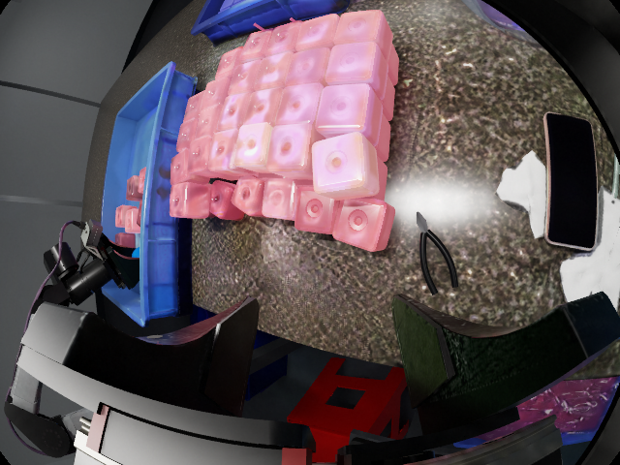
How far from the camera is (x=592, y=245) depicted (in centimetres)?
17.2

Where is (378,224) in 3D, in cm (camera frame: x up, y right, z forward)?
(0.9, 7.3, 27.5)

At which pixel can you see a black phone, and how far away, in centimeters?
(576, 200), 18.5 centimeters

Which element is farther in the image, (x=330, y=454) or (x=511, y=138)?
(x=330, y=454)

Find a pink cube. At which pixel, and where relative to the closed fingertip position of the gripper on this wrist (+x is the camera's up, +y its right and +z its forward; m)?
(356, 112), offset (0.150, 0.038, 0.093)

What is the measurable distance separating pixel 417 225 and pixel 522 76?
0.262 meters

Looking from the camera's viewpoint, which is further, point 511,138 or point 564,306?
point 511,138

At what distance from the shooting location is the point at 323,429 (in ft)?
2.115

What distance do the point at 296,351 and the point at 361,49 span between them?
4.240 feet

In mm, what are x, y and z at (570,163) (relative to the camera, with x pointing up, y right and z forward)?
(81, 303, 189)

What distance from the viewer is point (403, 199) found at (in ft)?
1.024

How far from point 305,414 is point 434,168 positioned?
83.7cm

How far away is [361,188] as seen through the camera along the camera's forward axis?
0.237 m

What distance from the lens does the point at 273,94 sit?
28.8cm

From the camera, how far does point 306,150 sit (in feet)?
0.860

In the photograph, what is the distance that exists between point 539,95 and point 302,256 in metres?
0.411

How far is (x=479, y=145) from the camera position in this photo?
0.261 meters

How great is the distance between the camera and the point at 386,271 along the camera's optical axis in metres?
0.321

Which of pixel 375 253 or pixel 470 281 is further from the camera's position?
pixel 375 253
